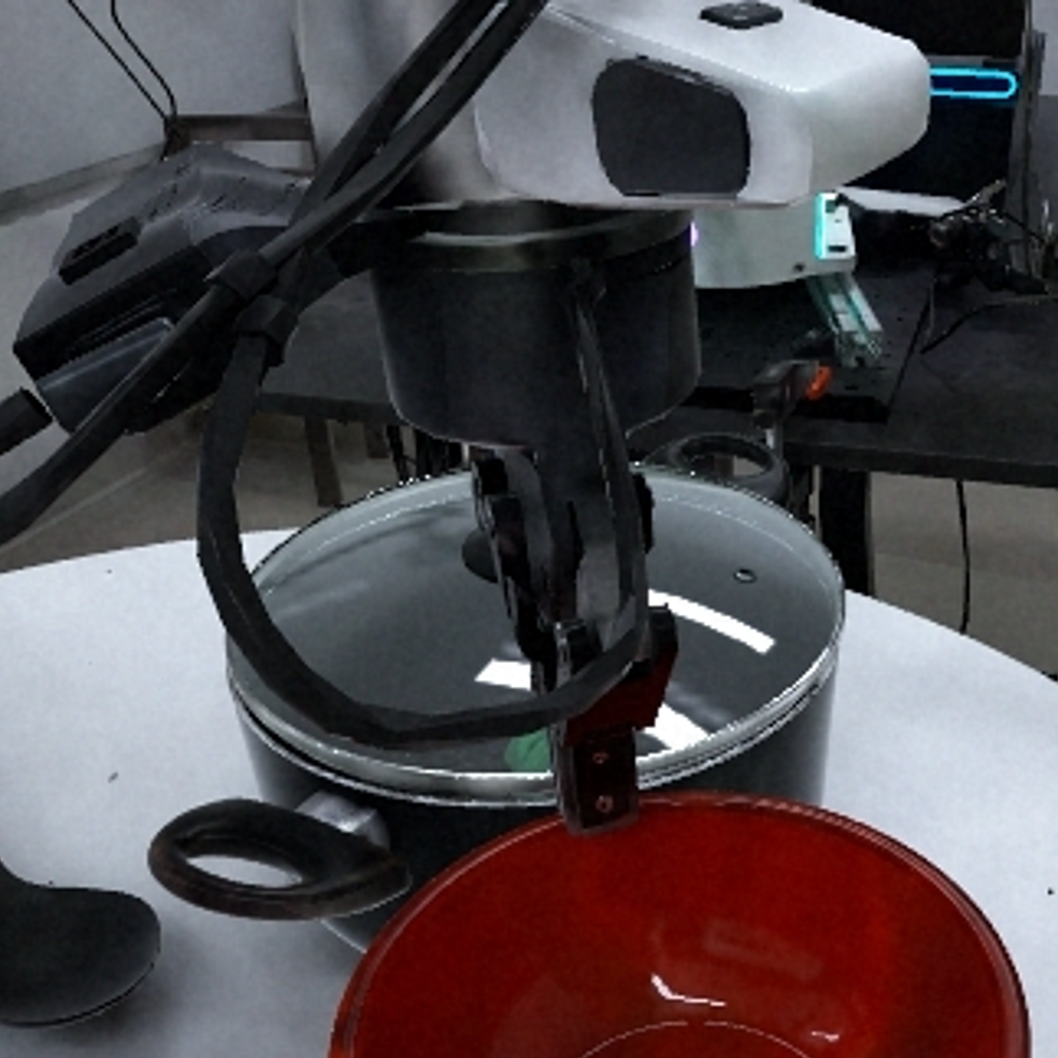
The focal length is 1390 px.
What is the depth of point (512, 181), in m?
0.265
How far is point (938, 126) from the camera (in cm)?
123.0
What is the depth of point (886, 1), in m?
1.215
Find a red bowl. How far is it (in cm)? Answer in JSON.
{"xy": [594, 1007], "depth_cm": 38.9}
